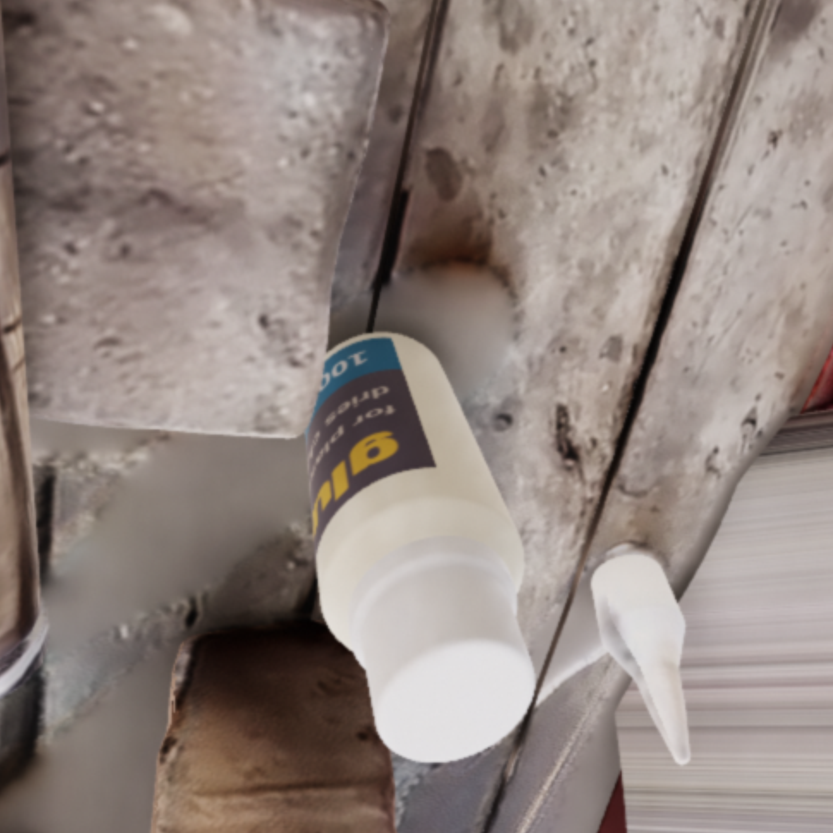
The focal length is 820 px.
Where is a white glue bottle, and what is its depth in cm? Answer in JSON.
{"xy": [373, 471], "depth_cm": 19.3}
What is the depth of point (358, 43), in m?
0.171
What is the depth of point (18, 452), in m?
0.158
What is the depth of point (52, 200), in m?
0.164
